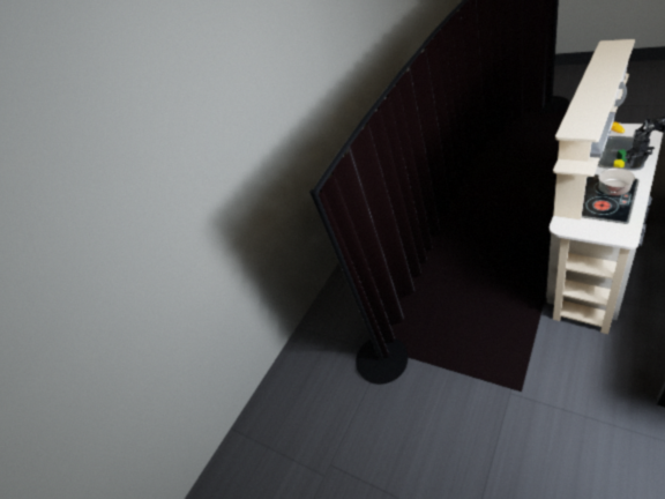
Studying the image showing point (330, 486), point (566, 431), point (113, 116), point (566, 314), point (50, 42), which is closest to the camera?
point (50, 42)

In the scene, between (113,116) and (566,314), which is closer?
(113,116)

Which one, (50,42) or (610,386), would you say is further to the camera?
(610,386)

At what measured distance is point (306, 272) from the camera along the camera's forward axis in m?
2.352

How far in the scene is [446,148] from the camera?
8.102ft

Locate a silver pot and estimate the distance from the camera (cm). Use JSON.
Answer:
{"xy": [618, 186], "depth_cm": 154.8}

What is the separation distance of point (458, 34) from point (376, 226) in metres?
1.280

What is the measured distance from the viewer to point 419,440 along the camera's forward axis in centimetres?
171.8

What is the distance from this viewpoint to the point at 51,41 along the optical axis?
1194 millimetres

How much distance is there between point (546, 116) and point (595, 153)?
1.958 metres

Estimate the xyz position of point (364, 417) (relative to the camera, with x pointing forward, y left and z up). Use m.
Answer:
(1.863, -0.144, -0.749)

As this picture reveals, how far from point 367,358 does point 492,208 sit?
1237 millimetres

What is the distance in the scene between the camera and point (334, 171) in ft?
4.946

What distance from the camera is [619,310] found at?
1.761 meters

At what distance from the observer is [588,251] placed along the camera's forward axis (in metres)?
1.639

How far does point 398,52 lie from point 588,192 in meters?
1.747

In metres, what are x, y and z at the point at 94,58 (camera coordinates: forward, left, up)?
(1.289, 0.704, 0.566)

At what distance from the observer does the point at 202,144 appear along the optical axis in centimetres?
165.2
